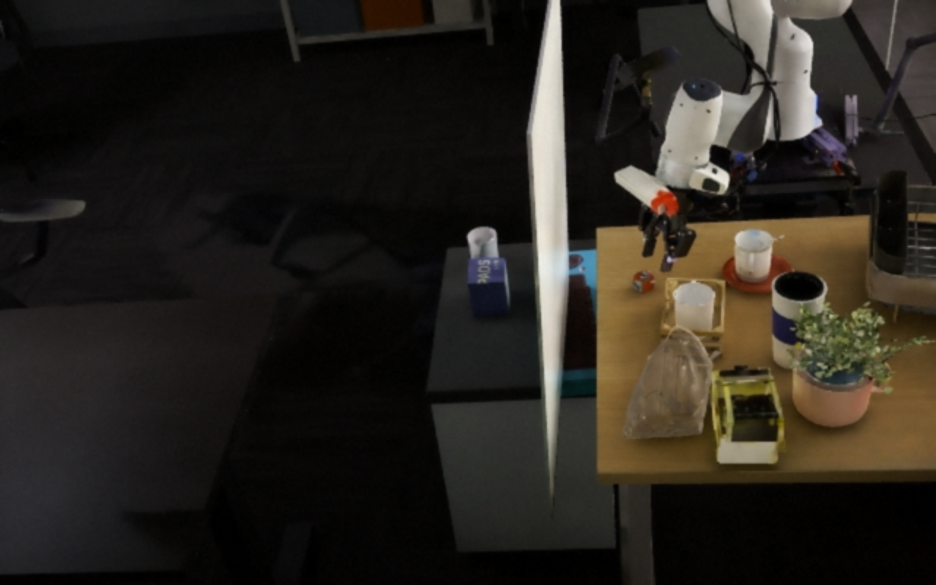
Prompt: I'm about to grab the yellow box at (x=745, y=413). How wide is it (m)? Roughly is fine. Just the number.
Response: 0.1

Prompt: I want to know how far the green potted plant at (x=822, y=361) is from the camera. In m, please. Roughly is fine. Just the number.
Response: 1.7

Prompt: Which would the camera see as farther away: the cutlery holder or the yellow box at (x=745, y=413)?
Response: cutlery holder

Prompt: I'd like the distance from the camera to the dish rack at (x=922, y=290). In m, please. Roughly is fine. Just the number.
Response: 1.8

